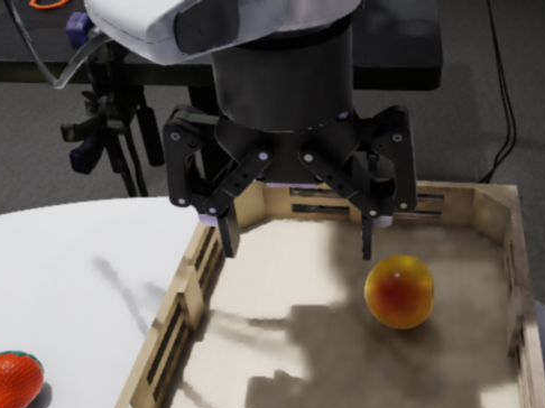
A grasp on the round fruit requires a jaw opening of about 2.1 inches.
